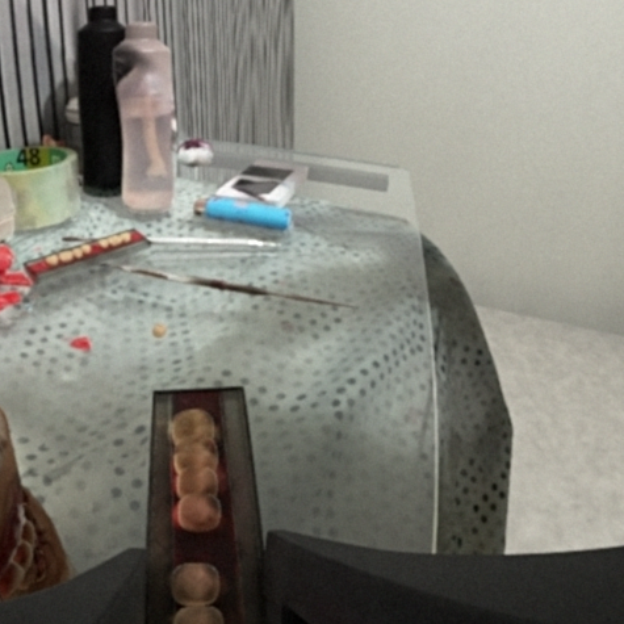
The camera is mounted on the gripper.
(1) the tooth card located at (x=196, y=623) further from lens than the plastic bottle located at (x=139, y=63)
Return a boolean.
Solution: False
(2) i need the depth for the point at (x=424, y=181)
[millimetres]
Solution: Depth: 1831 millimetres.
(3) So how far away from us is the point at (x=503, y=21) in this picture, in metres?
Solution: It's roughly 1.473 metres from the lens.
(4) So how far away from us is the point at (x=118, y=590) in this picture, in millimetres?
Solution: That's 43 millimetres.
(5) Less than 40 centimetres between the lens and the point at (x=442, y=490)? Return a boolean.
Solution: True
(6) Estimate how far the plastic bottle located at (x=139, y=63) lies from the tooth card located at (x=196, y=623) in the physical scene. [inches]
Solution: roughly 14.0 inches
